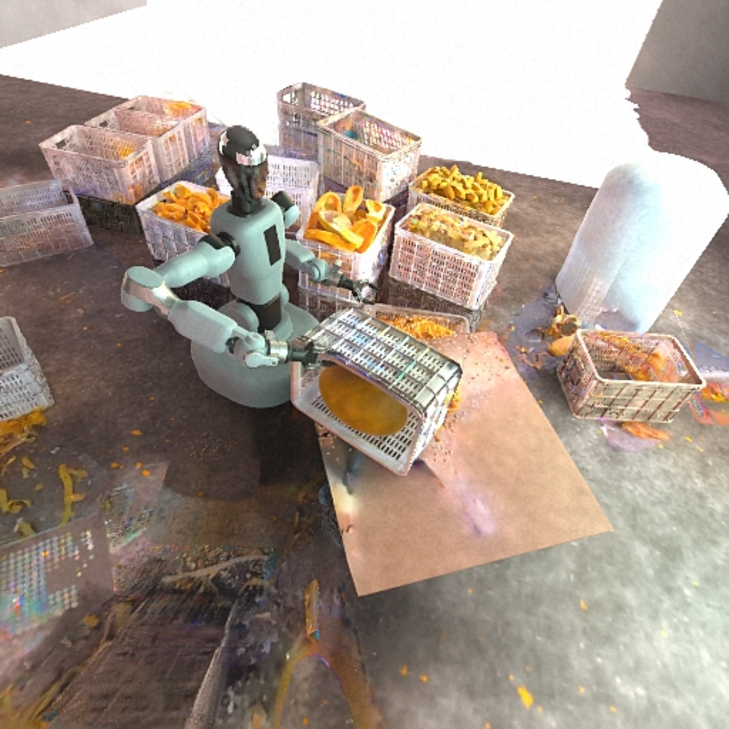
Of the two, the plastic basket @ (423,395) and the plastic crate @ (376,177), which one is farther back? It would be the plastic crate.
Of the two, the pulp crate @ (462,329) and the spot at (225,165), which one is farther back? It would be the pulp crate @ (462,329).
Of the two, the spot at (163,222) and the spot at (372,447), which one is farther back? It would be the spot at (163,222).
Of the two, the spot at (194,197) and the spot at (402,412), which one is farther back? It would be the spot at (194,197).
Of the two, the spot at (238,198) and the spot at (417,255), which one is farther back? It would be the spot at (417,255).
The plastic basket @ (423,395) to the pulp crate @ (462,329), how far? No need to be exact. Straight line: 1.0 m.
